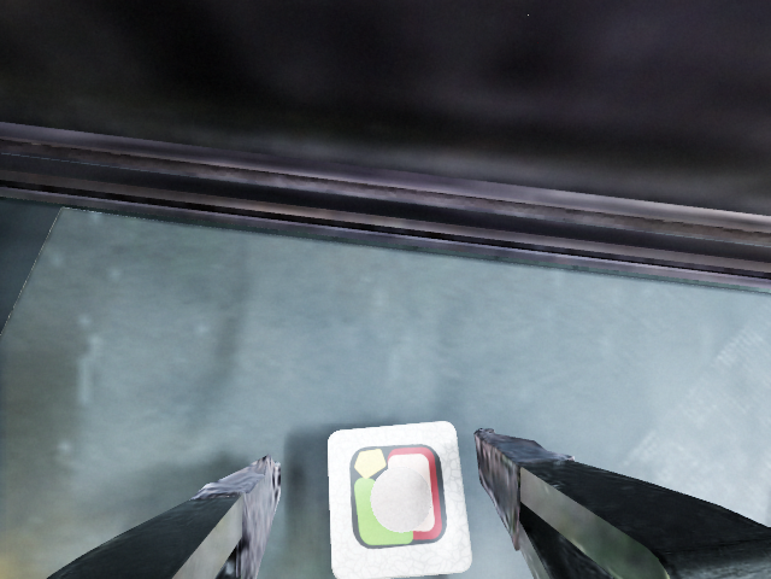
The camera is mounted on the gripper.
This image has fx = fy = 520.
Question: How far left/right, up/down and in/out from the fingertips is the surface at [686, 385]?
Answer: right: 11 cm; up: 0 cm; forward: 2 cm

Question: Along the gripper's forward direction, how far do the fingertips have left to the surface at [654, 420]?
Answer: 2 cm

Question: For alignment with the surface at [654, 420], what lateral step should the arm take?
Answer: right: 10 cm

